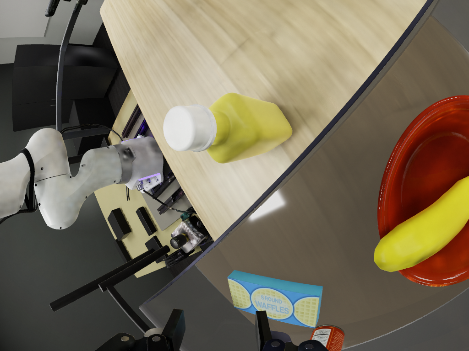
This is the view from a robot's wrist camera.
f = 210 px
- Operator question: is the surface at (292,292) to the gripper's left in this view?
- no
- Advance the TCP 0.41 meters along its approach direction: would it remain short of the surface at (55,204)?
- no
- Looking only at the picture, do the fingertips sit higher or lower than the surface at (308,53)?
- The fingertips are lower in the picture.
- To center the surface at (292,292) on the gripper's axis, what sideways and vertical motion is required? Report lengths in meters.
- Move the gripper 0.08 meters right and 0.03 meters down.
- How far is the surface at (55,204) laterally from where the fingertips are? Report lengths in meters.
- From here, 0.39 meters left.
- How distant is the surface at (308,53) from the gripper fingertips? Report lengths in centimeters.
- I estimate 25 centimeters.
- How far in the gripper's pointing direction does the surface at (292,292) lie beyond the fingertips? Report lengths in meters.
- Something like 0.09 meters.
